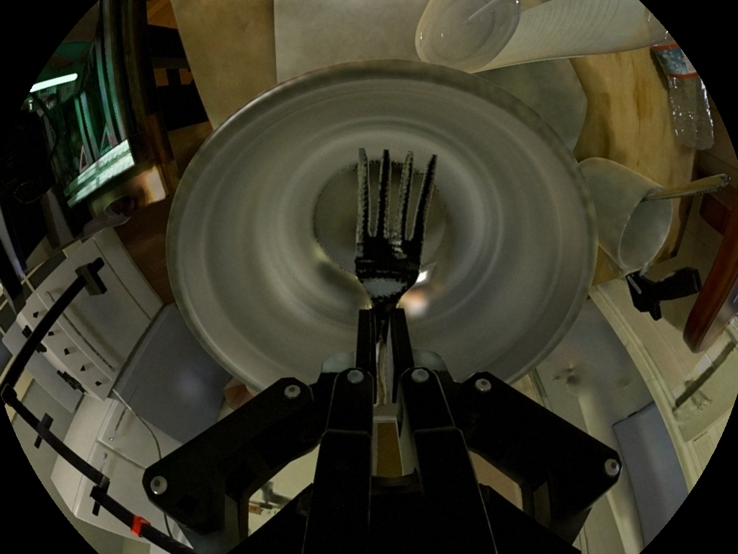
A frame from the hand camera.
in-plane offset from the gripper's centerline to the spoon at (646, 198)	Right by 7.8 inches, then up by 3.0 inches.
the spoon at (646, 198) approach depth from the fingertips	1.1 inches.
